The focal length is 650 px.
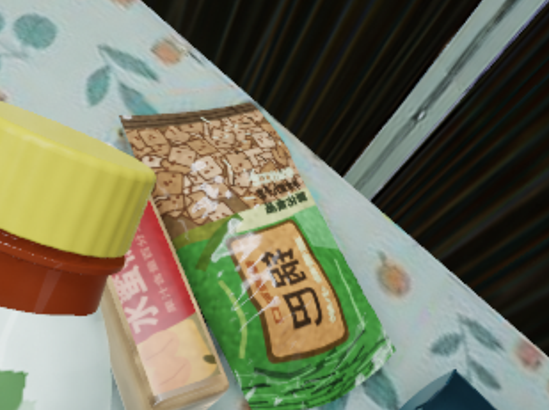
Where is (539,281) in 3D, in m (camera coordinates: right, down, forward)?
(0.331, 0.100, 0.866)

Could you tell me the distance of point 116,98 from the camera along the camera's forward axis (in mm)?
439

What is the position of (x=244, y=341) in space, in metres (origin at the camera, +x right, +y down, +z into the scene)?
(-0.017, 0.077, 0.358)

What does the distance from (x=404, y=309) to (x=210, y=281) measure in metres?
0.136

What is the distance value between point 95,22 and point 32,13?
0.044 m

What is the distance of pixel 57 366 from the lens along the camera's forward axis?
99 mm

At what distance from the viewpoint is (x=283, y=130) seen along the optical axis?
18.77 inches

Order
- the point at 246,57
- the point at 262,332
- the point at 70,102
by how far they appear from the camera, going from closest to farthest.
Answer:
1. the point at 262,332
2. the point at 70,102
3. the point at 246,57

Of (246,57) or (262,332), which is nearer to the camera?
(262,332)

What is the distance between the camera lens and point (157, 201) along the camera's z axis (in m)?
0.390

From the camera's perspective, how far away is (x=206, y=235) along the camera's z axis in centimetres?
37.7

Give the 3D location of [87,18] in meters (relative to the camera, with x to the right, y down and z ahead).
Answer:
(-0.135, -0.134, 0.468)

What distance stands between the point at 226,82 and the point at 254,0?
499mm

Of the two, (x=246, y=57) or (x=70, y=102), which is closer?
(x=70, y=102)

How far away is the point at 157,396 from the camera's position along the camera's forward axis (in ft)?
0.959

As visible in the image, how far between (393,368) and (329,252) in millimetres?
82

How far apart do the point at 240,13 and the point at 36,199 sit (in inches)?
35.96

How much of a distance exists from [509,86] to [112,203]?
2.661ft

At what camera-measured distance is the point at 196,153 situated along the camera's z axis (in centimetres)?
40.0

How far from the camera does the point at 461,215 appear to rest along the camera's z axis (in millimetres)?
944

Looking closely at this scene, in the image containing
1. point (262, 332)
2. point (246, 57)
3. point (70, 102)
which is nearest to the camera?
point (262, 332)

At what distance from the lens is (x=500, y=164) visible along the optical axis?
0.876 metres
